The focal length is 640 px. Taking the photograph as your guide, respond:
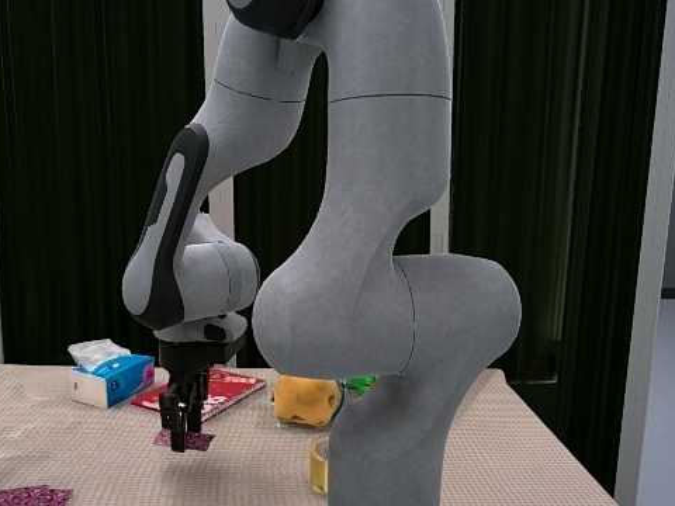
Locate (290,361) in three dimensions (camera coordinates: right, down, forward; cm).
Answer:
(-4.0, 9.2, 54.2)

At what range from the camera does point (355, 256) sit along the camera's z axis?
0.540 meters

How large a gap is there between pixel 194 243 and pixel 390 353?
39.3cm

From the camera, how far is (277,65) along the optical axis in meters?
0.684

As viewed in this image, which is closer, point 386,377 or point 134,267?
point 386,377

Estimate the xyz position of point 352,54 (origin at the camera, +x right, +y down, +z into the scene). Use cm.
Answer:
(1.2, -16.8, 54.6)

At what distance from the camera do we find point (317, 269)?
546mm

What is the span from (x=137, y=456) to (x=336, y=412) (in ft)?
1.142

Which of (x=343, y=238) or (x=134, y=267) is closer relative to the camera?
(x=343, y=238)

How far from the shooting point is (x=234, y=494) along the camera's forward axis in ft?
2.987

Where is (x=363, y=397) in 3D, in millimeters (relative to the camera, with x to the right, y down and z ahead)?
(26, 144, 649)

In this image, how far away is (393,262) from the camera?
58.4cm

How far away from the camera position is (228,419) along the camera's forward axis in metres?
1.146

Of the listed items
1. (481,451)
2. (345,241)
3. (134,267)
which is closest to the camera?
(345,241)

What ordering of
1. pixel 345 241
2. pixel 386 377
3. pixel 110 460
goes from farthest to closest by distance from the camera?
pixel 110 460, pixel 386 377, pixel 345 241

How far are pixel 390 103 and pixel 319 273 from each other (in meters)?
0.153

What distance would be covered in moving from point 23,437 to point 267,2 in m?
0.857

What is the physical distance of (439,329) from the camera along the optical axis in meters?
0.566

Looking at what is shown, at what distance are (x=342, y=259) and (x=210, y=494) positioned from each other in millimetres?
531

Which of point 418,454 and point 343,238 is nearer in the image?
point 343,238

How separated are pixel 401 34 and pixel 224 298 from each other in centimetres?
41.0

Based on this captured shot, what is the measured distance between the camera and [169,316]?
2.478ft

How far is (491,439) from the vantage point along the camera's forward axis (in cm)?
110.9
